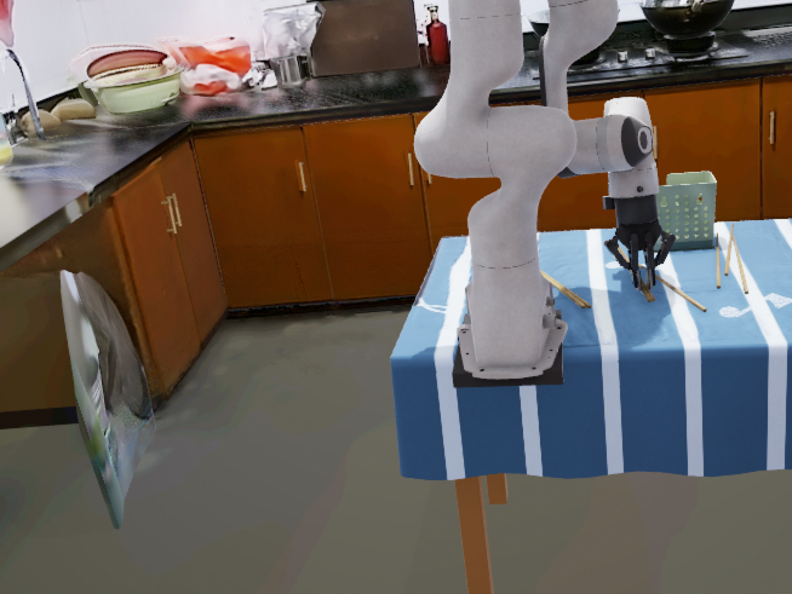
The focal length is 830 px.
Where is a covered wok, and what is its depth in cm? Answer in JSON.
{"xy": [686, 1], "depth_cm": 284.9}
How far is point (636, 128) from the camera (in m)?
1.394
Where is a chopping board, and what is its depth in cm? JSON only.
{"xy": [407, 55], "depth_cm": 329.1}
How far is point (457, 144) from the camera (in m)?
1.260
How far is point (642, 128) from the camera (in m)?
1.409
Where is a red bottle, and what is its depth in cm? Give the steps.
Pixel: (435, 33)
Opposite edges: (432, 5), (440, 65)
Apparent size = sqrt((440 - 432)^2 + (65 - 5)^2) = 61 px
Physical size ≈ 23.4 cm
Depth = focal length * physical size / apparent size = 830 * 23.4 / 61 = 318.4 cm
